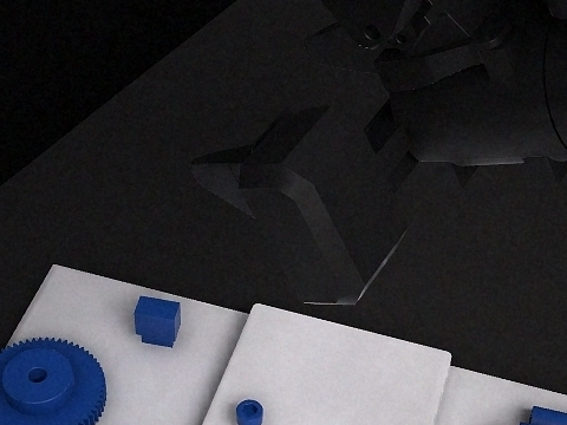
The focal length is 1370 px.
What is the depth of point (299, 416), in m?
0.662
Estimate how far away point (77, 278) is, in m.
0.724
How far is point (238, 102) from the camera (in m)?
0.836
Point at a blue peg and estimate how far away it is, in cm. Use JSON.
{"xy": [158, 318], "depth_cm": 68.0}
